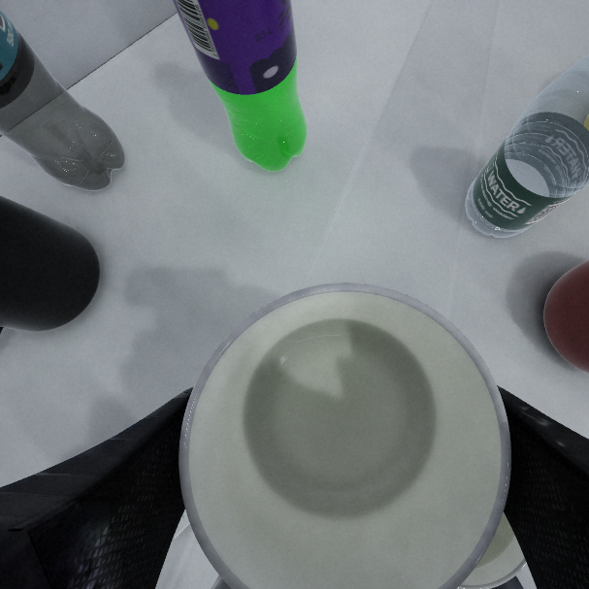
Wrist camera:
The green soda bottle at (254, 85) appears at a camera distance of 0.212m.
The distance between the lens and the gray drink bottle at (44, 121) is 0.236m.
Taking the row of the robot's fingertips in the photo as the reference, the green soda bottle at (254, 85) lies above it.
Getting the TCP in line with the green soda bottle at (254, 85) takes 0.051m to the left and 0.126m up.
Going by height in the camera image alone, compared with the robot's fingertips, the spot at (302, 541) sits lower.
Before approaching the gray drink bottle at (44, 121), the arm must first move 0.196m to the left and 0.110m up.
